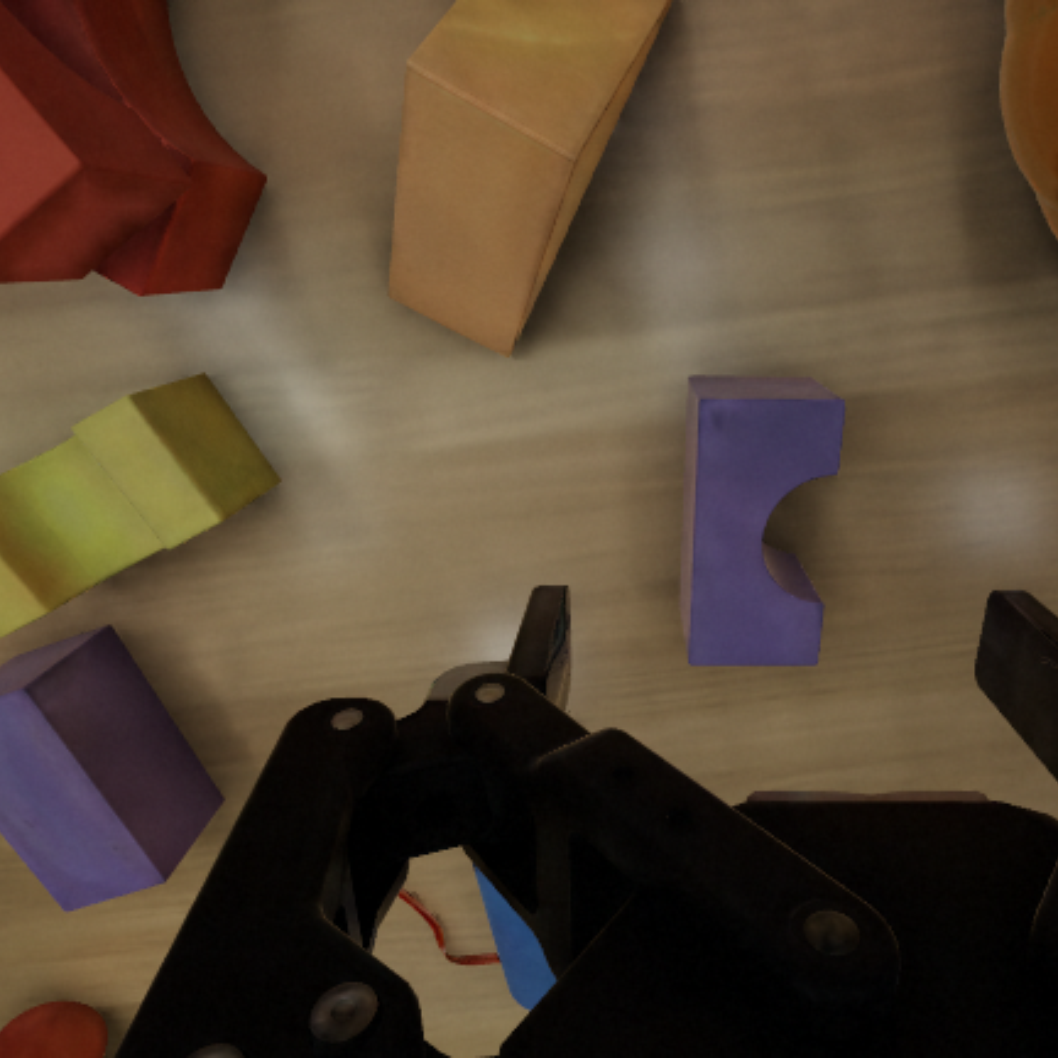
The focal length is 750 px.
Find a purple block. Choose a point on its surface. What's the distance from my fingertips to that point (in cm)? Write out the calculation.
Where the fingertips would meet: at (766, 603), depth ≈ 16.6 cm
Purple block: at (118, 799), depth ≈ 22.8 cm
Ahead = object depth - fingertip depth = 22.8 - 16.6 = 6.2 cm
Right of the fingertips ≈ -18.6 cm
Down from the fingertips ≈ 6.6 cm
Distance = √(ahead² + right² + down²) = √(6.2² + (-18.6)² + 6.6²) = 20.7 cm
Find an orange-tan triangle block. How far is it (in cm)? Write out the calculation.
Location: (486, 202)
Edge pixels: (404, 95), (590, 179)
Size in pixels = √((590 - 404)² + (179 - 95)²) = 204 px
Physical size ≈ 4.7 cm
Depth = focal length × physical size / size in pixels = 750 × 4.7 / 204 = 17.3 cm
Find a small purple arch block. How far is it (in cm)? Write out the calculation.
Location: (726, 449)
Edge pixels: (756, 666), (766, 377)
Size in pixels = √((766 - 756)² + (666 - 377)²) = 289 px
Physical size ≈ 8.0 cm
Depth = focal length × physical size / size in pixels = 750 × 8.0 / 289 = 20.8 cm
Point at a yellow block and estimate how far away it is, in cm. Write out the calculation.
Location: (184, 464)
Edge pixels: (55, 445), (124, 567)
Size in pixels = √((124 - 55)² + (567 - 445)²) = 140 px
Physical size ≈ 3.7 cm
Depth = focal length × physical size / size in pixels = 750 × 3.7 / 140 = 19.8 cm
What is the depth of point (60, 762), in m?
0.218
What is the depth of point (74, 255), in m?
0.160
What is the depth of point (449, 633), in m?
0.250
